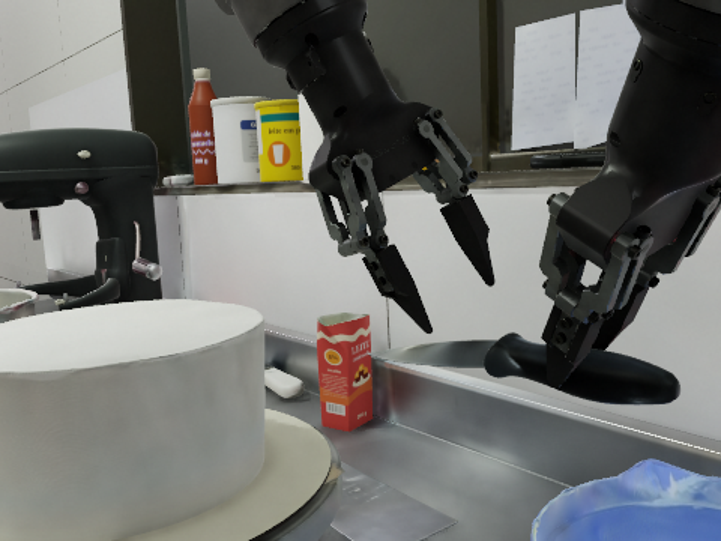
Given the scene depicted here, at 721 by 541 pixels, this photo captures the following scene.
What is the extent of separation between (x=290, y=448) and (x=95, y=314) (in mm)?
175

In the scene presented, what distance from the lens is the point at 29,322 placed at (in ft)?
1.612

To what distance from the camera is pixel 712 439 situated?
57.3 centimetres

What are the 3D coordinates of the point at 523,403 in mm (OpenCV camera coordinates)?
(167, 136, 696)

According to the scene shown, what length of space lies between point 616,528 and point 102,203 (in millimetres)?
1012

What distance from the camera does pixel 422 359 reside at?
0.439 meters

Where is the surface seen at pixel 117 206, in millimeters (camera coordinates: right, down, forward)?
(-427, -112, 1206)

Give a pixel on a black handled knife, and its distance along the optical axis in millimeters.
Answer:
[506,352], 383 millimeters

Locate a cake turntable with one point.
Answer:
(304,528)

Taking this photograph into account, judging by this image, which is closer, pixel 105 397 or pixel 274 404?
pixel 105 397

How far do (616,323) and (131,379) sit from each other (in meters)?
0.252

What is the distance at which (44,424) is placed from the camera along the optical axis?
35.6 cm

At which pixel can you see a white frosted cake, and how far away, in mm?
(74, 460), 361 mm

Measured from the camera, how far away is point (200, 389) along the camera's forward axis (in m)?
0.387

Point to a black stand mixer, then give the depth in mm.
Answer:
(56, 172), 1129 mm

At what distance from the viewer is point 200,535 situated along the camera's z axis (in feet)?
1.226

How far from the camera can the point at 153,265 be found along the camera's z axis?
115.3 centimetres

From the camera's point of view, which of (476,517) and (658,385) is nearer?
(658,385)

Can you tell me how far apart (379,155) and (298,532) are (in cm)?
22.2

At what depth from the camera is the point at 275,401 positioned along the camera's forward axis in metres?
0.969

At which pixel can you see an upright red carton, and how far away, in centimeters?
(346, 350), 82.8 centimeters

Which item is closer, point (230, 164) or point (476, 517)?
point (476, 517)
